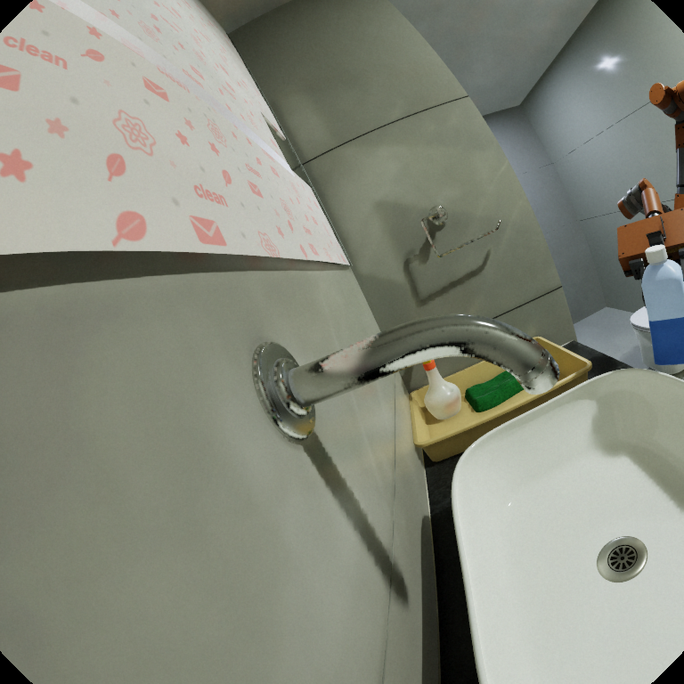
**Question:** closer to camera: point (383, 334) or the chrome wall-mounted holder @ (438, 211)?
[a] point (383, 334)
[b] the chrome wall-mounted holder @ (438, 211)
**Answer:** [a] point (383, 334)

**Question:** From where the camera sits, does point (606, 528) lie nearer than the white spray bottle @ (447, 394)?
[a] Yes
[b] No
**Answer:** [a] Yes

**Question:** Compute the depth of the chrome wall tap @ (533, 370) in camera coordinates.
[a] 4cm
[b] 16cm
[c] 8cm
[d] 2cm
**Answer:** [b] 16cm

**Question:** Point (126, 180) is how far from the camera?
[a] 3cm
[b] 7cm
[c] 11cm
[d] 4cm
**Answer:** [c] 11cm

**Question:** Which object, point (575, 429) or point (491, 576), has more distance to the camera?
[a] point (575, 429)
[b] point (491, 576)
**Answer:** [a] point (575, 429)

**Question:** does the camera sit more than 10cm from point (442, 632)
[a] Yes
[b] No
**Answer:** [a] Yes

